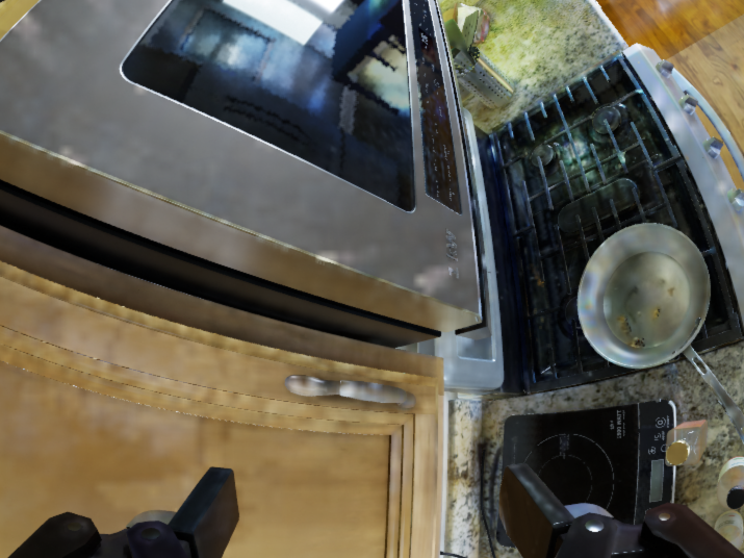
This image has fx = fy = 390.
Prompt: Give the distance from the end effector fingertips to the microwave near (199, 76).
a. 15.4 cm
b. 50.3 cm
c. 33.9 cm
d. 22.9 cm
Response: d. 22.9 cm

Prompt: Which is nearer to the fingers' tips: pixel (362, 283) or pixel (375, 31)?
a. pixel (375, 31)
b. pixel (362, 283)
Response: b. pixel (362, 283)

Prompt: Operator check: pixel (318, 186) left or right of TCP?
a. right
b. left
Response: b. left

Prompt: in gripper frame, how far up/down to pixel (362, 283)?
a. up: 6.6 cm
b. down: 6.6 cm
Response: a. up: 6.6 cm

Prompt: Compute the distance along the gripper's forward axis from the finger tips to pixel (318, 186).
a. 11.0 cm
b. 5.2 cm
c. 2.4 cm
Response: a. 11.0 cm

